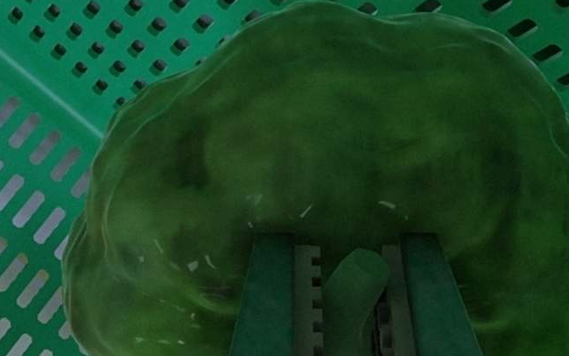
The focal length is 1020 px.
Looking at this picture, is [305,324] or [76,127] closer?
[305,324]

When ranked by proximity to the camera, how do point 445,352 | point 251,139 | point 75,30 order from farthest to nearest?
point 75,30
point 251,139
point 445,352

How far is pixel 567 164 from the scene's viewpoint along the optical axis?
135 millimetres

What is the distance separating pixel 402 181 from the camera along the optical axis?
0.12 m

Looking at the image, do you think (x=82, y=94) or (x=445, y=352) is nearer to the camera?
(x=445, y=352)

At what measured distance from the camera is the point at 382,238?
126mm

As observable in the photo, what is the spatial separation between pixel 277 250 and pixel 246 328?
0.01 m

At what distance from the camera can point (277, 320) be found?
0.11m

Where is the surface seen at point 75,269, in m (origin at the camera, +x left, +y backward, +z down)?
(0.029, -0.143, 0.013)

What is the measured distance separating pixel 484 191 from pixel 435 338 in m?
0.03

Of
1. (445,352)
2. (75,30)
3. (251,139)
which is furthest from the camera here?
(75,30)

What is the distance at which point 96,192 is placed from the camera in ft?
0.45

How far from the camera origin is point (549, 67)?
0.679 feet

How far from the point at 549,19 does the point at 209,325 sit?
0.336ft

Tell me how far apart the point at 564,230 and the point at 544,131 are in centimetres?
1.3

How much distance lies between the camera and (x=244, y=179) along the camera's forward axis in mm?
126

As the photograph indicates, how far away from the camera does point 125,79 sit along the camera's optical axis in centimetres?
28.1

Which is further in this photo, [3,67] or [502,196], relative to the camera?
[3,67]

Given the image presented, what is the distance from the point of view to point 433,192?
12.3cm

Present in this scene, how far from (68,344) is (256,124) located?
18.4 centimetres

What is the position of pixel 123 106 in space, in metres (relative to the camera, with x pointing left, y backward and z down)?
(0.023, -0.150, -0.010)

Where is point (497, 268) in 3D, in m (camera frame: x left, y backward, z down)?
(-0.027, -0.128, 0.011)
